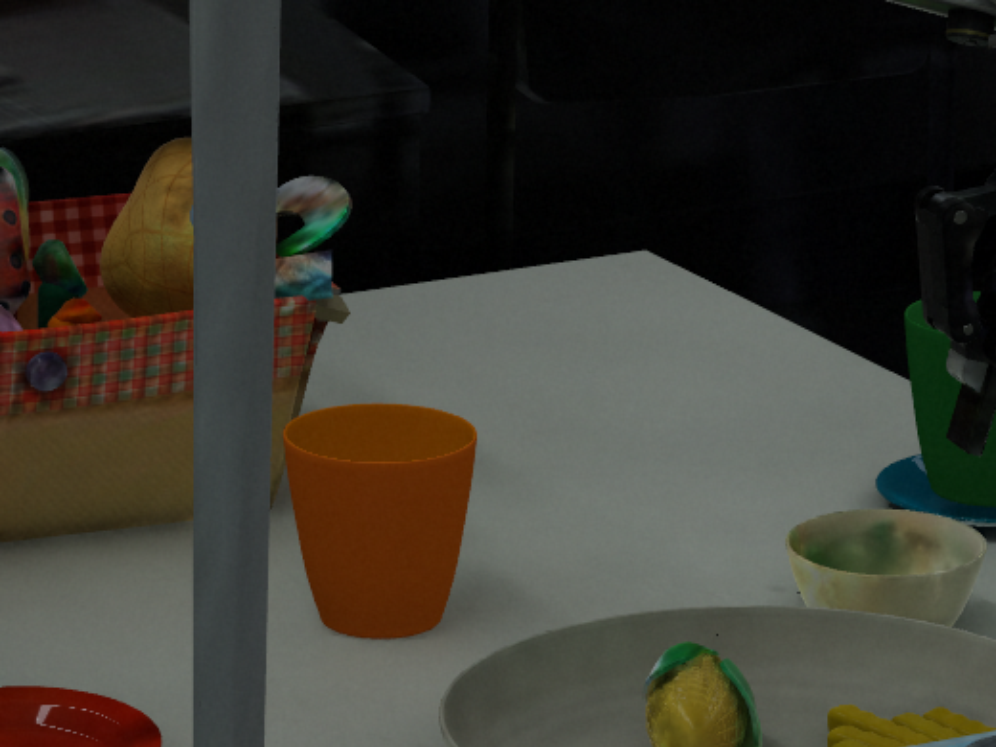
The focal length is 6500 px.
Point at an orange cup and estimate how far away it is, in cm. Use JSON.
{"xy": [414, 495], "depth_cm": 258.6}
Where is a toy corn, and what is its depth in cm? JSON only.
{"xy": [688, 724], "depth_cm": 244.0}
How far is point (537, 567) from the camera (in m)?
2.707
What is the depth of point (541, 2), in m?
4.461
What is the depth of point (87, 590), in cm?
266.1
